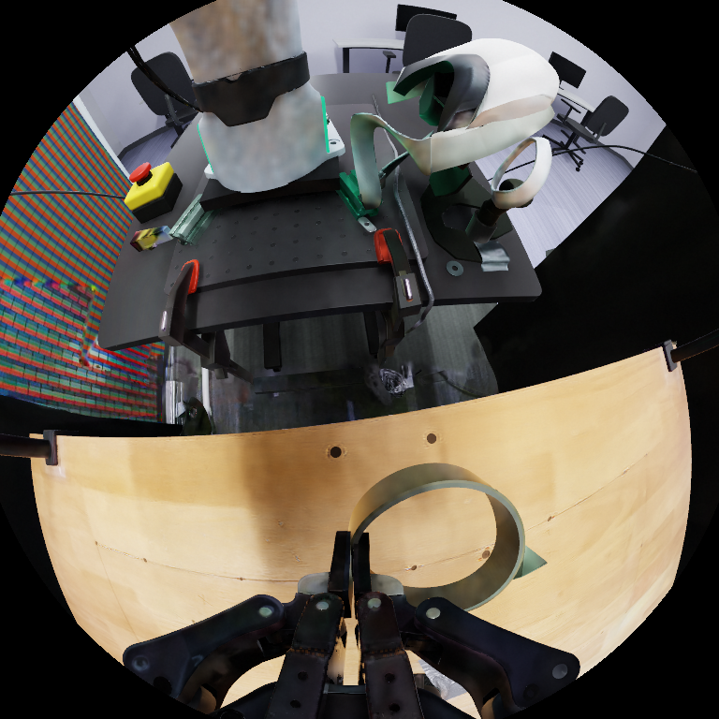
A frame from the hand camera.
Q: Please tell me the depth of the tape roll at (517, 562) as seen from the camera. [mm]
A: 81 mm
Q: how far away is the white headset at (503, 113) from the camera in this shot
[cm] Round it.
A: 11 cm
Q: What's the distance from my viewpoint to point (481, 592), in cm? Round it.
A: 9 cm
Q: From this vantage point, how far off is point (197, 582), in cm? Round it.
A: 16 cm
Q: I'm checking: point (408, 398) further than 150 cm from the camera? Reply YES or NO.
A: NO
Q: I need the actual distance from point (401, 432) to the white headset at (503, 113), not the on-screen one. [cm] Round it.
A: 26 cm
